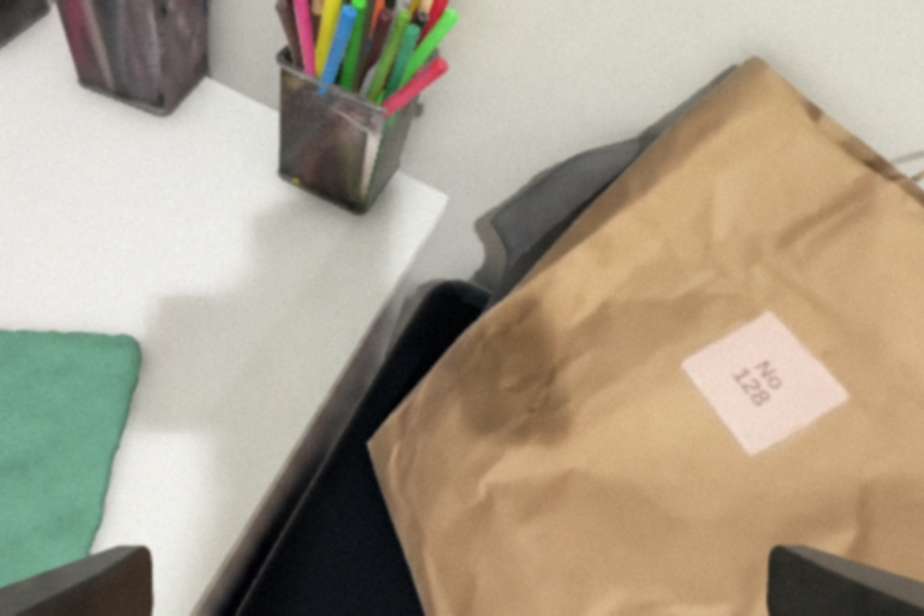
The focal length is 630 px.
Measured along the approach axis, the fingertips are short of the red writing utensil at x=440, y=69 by 9.8 inches.
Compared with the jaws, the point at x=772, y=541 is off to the right.
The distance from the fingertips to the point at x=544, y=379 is 9.4 inches.
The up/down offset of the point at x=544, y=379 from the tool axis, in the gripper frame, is 0.7 inches down.
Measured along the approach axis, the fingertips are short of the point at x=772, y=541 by 6.3 inches.
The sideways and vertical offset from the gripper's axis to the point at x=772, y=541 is 5.3 inches right and 2.7 inches down.
